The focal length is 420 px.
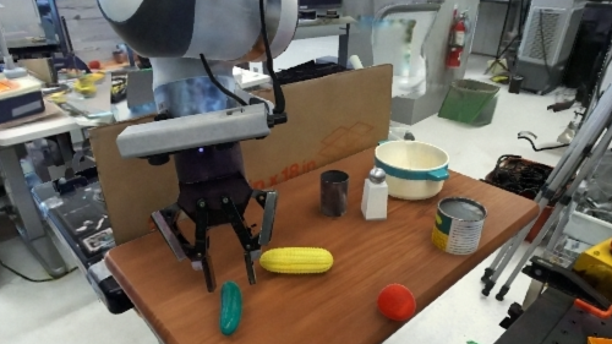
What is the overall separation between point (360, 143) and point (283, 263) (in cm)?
43.7

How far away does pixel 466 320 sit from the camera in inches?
57.19

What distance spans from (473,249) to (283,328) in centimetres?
28.9

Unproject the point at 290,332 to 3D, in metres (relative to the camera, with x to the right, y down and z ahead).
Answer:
(-0.017, 0.174, 0.445)

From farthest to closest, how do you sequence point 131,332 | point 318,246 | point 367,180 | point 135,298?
point 131,332 → point 367,180 → point 318,246 → point 135,298

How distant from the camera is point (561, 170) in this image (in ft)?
4.432

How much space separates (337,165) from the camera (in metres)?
0.825

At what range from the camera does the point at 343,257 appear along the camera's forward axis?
1.849ft

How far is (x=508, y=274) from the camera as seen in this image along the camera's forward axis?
167.7cm

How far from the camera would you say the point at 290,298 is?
1.615 ft

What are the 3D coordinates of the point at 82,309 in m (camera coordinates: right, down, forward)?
(-0.805, 0.495, 1.481)

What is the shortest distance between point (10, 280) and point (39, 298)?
0.190m

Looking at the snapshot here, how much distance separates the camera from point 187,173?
43.9 centimetres

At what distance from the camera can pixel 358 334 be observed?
17.42 inches

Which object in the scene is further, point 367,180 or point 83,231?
point 83,231

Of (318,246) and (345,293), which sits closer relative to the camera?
(345,293)

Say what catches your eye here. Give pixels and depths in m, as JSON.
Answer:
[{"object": "clamp", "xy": [588, 296], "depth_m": 0.527}, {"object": "green cucumber", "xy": [230, 302], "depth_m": 0.453}, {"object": "white salt shaker", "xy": [371, 206], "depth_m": 0.637}]

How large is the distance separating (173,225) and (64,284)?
55.82 inches
